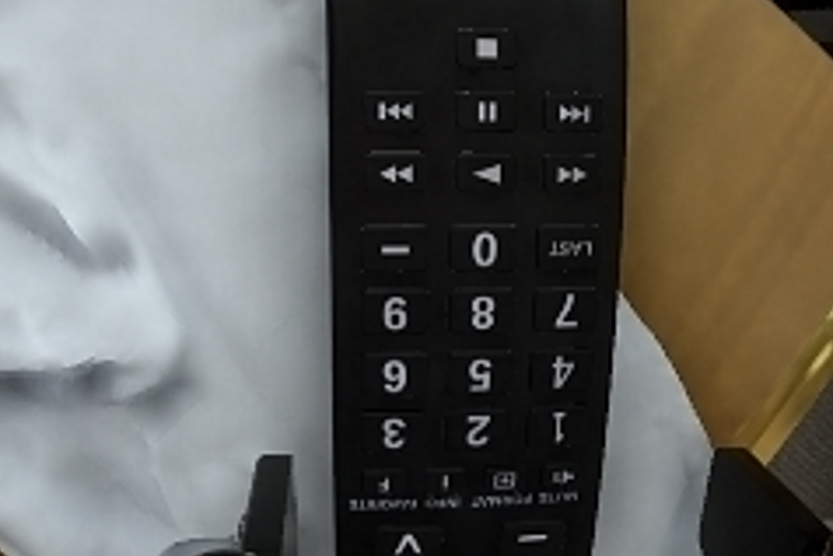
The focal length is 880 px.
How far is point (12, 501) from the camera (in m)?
0.15
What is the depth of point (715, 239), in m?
0.16
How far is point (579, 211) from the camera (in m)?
0.14
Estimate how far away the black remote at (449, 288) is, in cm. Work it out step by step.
Real size ~ 4.9 cm
Endpoints: (329, 288), (619, 288)
Size in pixels = 619 - 329 = 290 px
Depth = focal length * real size / size in pixels = 880 * 4.9 / 290 = 14.9 cm
